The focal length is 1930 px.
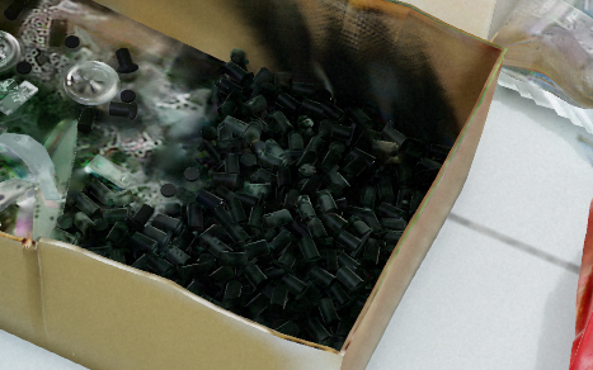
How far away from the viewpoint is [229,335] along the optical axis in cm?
100.1

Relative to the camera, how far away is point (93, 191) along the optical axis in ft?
3.799

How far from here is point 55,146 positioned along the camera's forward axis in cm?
118.4

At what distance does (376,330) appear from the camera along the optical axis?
106.7cm

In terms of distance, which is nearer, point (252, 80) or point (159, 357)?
point (159, 357)

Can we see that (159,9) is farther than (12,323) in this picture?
Yes

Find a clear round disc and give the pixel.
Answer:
[98, 77]

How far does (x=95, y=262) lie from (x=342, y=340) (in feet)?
0.536

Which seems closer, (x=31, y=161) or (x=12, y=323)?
(x=12, y=323)

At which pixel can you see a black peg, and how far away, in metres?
[304,160], 1.154 metres

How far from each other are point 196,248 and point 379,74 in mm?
163

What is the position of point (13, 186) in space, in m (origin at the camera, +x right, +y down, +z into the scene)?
(-0.170, 0.001, 1.156)

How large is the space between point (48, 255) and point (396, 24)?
0.894 feet

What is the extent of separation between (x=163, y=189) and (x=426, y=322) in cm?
17.9

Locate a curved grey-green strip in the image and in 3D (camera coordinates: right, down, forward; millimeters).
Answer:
(38, 162), at (-157, -13, 1172)

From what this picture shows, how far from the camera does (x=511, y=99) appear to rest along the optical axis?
49.15 inches

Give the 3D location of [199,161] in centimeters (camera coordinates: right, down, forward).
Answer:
(-5.9, -1.4, 118.9)

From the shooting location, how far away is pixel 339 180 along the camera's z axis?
45.33 inches

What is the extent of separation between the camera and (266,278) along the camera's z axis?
109.8 centimetres

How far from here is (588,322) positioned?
1.032m
